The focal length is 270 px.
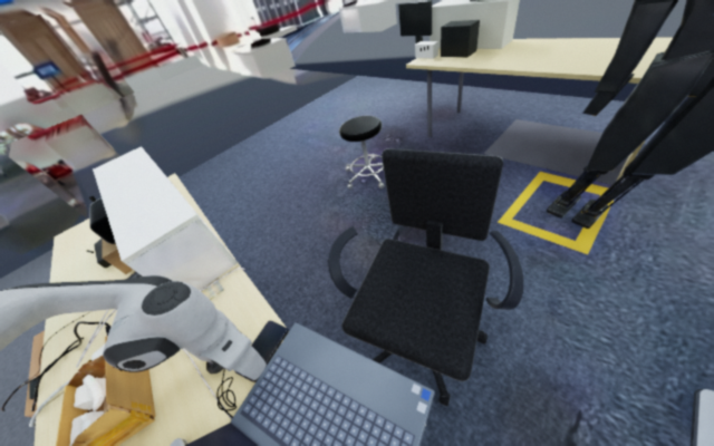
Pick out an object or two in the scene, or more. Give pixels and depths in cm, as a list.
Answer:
- stool (354, 128): 205.8 cm
- chair (427, 311): 96.9 cm

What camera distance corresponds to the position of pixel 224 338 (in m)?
0.541

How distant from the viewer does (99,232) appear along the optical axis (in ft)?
3.024

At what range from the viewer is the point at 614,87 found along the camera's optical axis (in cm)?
120.9

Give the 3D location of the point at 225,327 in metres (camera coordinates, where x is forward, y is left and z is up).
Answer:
(0.547, 0.266, -0.211)

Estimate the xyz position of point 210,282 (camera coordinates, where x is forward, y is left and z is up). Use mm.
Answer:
(901, 490, -199)

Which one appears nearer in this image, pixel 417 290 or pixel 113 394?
pixel 113 394

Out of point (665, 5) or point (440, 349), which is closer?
point (440, 349)

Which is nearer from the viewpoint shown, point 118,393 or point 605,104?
point 118,393

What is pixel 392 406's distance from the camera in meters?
0.551

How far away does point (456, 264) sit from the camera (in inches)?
42.44

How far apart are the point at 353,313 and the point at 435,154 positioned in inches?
25.39

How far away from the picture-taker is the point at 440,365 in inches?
33.39

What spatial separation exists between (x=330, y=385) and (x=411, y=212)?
2.325 ft

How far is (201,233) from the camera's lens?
0.811 m

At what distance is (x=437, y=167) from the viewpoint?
90.3 centimetres

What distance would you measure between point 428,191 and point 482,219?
21.6 cm

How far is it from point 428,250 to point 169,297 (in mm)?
936
